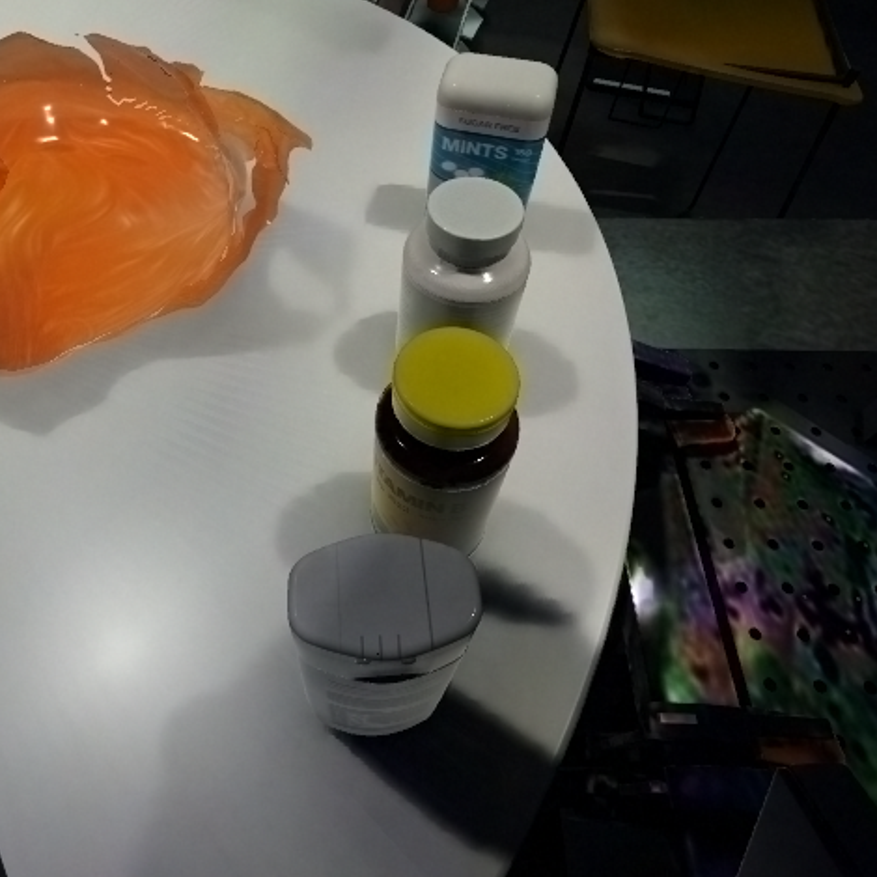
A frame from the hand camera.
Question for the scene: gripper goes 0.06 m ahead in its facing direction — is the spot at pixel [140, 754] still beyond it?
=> yes
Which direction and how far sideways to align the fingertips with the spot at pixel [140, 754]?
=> 0.077 m left
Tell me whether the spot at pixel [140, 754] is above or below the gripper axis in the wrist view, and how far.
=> 0.150 m down
